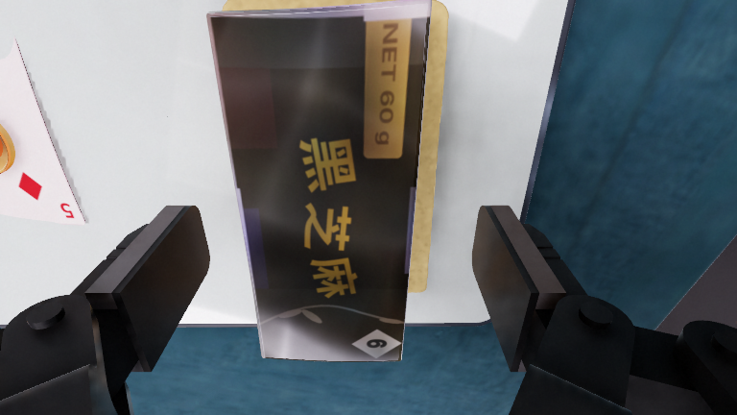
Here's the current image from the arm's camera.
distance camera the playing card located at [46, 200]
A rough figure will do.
17 centimetres
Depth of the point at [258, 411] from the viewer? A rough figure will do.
25 centimetres
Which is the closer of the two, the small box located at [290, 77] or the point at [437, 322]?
the small box located at [290, 77]
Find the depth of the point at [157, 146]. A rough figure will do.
16 centimetres
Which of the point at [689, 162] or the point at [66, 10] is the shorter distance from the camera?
the point at [66, 10]
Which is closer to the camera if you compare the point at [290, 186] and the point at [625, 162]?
the point at [290, 186]
